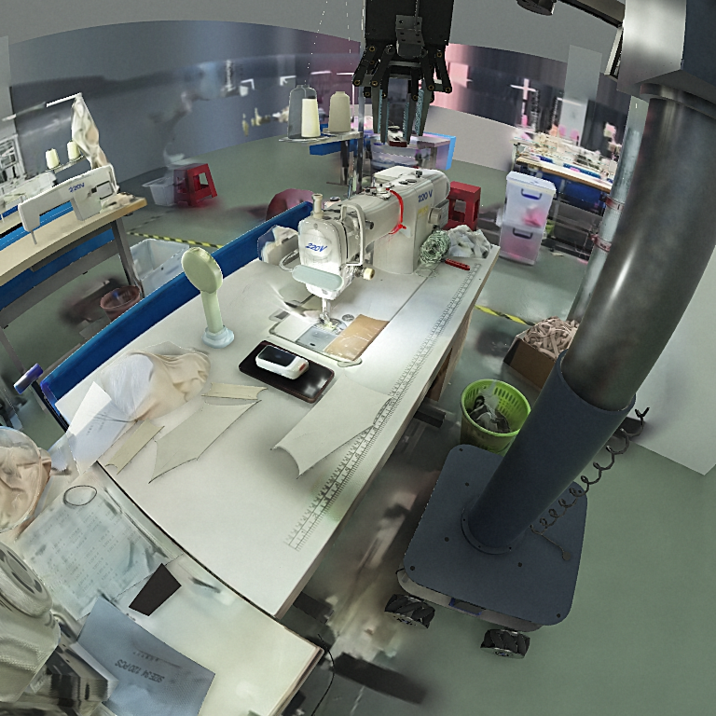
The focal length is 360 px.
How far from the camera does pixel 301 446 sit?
0.47m

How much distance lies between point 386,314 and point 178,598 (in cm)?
59.9

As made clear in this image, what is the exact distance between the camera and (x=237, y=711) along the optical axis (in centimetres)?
22.7

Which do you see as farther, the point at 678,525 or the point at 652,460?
the point at 652,460

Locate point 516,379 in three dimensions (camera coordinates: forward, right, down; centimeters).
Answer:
(168.3, 79.1, 11.0)

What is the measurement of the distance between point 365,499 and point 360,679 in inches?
24.84

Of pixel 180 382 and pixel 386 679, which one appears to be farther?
pixel 386 679

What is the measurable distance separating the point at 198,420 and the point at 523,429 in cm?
56.6

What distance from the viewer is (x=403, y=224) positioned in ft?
2.32

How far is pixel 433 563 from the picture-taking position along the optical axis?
0.80m

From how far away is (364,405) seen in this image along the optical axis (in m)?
0.53

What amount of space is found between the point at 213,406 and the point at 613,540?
4.796 feet

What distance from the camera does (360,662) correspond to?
785mm

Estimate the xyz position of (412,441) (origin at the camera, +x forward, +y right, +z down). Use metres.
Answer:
(1.409, 0.219, 0.335)

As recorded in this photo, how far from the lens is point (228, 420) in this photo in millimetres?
497

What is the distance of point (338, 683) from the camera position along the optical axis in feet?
2.40
